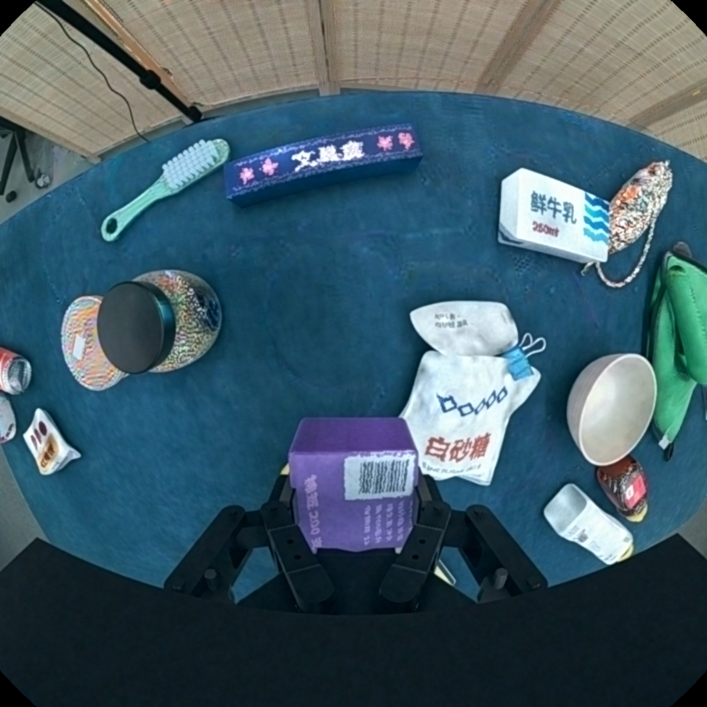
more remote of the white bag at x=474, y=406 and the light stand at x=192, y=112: light stand
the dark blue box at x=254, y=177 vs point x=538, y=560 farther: point x=538, y=560
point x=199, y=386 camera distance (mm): 301
